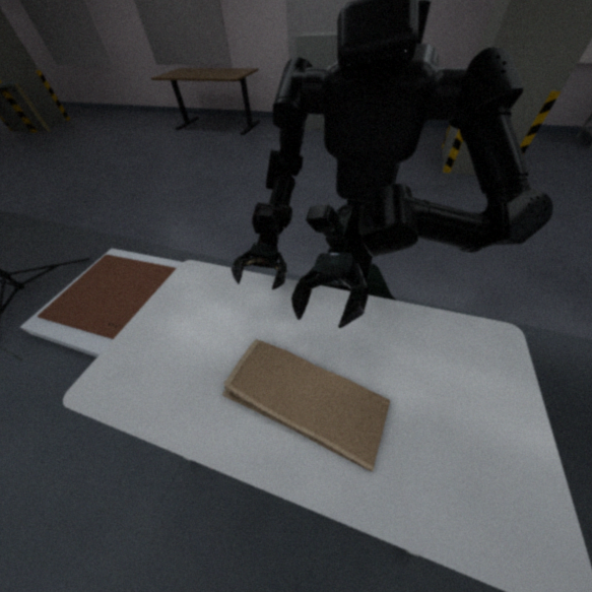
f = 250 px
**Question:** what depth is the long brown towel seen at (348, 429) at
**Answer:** roughly 59.1 centimetres

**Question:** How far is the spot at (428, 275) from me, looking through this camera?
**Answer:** roughly 197.7 centimetres

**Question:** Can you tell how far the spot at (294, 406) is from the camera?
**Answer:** roughly 62.2 centimetres

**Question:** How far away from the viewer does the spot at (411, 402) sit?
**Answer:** roughly 63.7 centimetres

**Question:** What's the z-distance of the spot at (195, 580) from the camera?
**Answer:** roughly 100.5 centimetres

